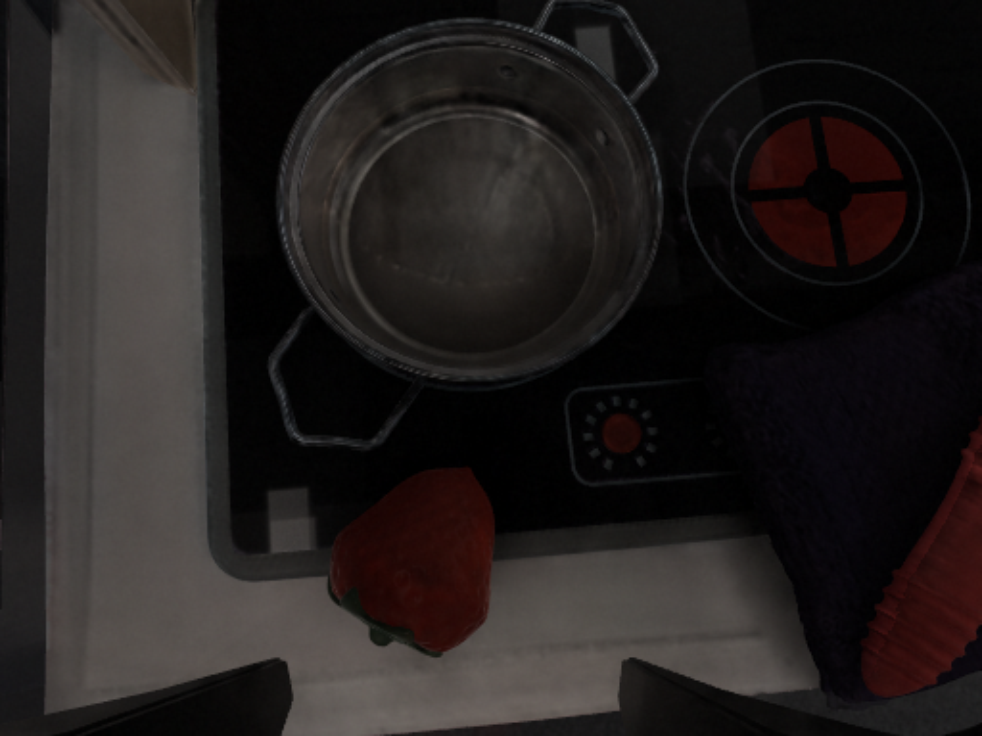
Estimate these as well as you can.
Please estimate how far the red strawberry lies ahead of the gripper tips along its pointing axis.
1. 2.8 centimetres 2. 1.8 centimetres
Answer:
1.
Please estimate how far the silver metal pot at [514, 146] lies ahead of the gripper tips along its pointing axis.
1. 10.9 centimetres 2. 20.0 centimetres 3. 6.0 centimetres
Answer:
1.
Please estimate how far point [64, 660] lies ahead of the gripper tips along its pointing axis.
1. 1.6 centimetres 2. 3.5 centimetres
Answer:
2.
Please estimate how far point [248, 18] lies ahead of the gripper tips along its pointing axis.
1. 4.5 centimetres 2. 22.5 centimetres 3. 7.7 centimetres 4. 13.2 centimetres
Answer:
4.
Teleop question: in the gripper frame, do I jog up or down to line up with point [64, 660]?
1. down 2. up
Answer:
1.
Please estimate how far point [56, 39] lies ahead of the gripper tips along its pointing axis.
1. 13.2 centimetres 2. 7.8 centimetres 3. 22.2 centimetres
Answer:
1.
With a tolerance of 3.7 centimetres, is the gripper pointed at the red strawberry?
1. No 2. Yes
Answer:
2.
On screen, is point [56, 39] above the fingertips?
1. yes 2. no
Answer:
1.
